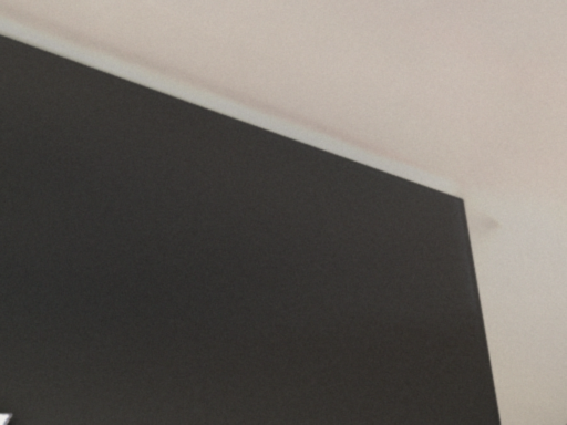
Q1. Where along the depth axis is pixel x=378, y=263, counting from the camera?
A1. 31.9 centimetres.

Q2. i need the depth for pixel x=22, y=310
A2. 23.5 centimetres.

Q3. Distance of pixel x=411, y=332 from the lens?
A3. 29.5 centimetres.

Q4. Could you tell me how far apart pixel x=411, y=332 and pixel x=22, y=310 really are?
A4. 16.8 centimetres.

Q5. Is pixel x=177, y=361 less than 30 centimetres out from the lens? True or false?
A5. True.

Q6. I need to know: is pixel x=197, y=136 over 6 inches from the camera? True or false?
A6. True.

